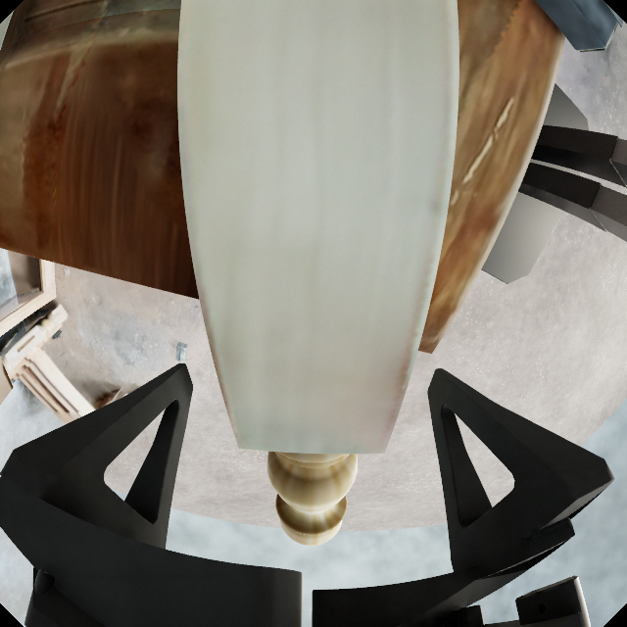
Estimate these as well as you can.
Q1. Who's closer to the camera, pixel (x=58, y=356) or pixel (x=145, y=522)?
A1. Pixel (x=145, y=522)

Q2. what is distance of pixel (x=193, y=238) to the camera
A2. 7.0 cm

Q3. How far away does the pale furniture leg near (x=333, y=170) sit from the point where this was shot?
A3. 6.1 cm

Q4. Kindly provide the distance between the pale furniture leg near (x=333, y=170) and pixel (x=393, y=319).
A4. 4.4 cm

